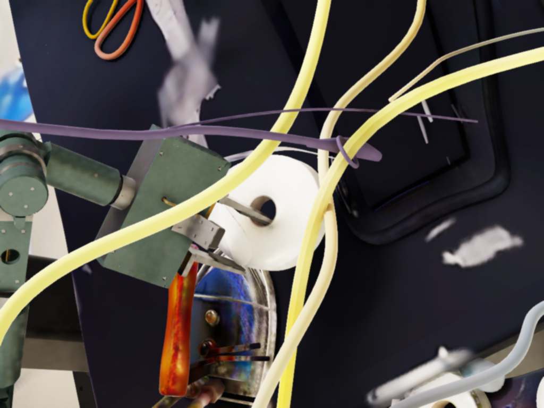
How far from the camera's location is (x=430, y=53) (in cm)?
115.1

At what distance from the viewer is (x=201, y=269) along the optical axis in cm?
131.3

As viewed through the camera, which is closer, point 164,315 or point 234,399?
point 234,399

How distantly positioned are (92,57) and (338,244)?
53.0 cm

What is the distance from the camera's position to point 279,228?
113.7 centimetres

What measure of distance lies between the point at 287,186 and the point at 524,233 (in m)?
0.26

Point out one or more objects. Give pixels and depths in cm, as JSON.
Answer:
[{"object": "scissors", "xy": [103, 30], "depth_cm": 150.5}, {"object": "yellow hoses", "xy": [410, 98], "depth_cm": 71.5}]

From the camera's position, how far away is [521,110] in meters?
1.11

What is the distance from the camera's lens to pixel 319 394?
119.9 centimetres

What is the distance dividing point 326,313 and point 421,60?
1.020 feet

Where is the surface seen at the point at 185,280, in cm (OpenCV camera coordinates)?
(-10.1, 8.9, 119.8)

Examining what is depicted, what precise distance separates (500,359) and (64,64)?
3.035 feet

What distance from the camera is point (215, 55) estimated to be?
1.38 metres

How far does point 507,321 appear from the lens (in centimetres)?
107.9

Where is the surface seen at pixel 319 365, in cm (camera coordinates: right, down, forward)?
(5.5, 18.8, 120.5)

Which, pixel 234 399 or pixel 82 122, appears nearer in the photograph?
pixel 234 399

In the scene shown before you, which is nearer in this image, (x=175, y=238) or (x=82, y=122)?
(x=175, y=238)

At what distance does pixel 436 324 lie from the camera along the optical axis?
1126 millimetres
